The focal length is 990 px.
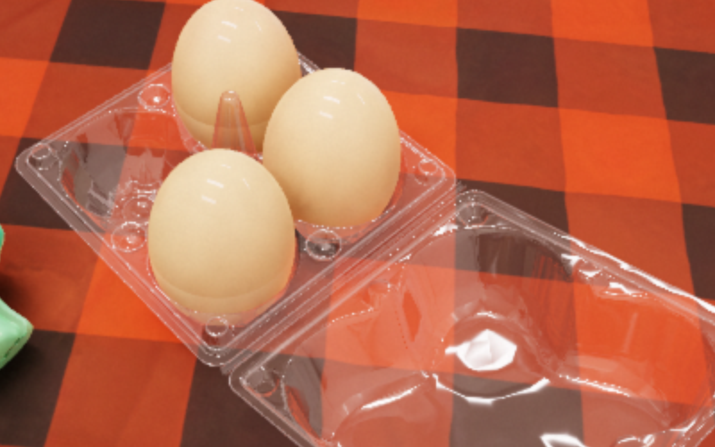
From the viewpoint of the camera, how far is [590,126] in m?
0.384

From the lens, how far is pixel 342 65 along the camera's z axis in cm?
39.6

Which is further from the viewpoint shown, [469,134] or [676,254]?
[469,134]

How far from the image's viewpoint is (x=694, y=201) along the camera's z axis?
36.5 centimetres

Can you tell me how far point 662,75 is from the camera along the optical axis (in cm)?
40.2

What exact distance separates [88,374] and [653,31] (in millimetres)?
267

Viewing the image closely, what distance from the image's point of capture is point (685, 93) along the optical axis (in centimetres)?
39.7

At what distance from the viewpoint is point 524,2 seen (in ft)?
1.392

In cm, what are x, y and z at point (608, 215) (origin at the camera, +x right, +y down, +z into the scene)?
(8.9, -0.3, 35.8)

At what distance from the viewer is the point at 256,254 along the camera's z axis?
27.9cm

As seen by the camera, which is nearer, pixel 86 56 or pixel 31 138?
pixel 31 138

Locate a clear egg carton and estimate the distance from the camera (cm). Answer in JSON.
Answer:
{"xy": [529, 371], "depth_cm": 30.8}

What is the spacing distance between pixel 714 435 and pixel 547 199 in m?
0.098

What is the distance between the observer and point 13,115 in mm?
370

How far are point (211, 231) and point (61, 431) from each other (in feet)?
0.271

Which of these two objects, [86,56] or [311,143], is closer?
[311,143]

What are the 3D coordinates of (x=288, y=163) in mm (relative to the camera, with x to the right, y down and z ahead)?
(-21, -18, 300)

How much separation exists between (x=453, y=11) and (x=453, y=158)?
0.266ft
